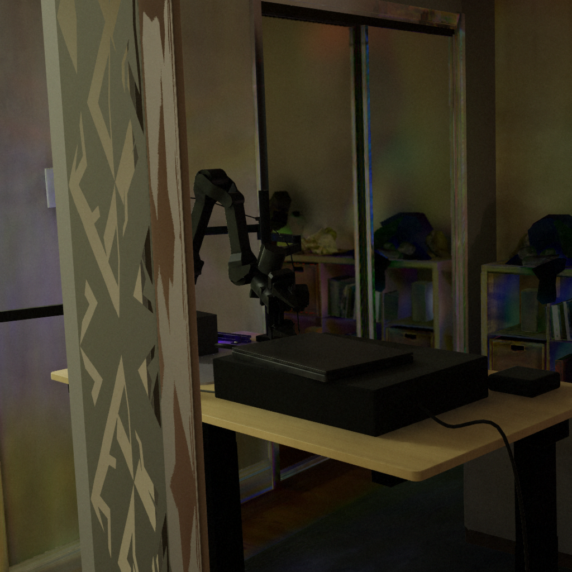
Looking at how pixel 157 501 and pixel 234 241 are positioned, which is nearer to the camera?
pixel 157 501

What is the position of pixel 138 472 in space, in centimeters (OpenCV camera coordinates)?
(-15.6, 19.7, 101.0)

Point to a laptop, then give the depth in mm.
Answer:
[337,357], 1959 mm

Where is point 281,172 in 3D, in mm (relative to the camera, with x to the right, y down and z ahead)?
(-20, -476, 4030)

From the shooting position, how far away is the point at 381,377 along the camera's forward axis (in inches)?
73.36

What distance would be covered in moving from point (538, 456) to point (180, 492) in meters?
1.11

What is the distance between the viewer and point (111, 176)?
932mm

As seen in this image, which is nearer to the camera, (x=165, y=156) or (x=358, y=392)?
(x=165, y=156)

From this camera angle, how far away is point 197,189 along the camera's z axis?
2.42 m

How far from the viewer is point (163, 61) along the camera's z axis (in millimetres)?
933

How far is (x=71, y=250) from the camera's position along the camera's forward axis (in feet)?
2.96

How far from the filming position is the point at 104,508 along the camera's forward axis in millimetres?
976

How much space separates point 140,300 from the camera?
998mm

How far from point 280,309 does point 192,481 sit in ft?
4.27

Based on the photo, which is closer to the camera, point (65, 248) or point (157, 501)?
point (65, 248)

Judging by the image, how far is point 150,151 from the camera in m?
0.96

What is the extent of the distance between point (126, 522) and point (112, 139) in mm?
395

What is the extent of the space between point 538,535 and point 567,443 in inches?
32.27
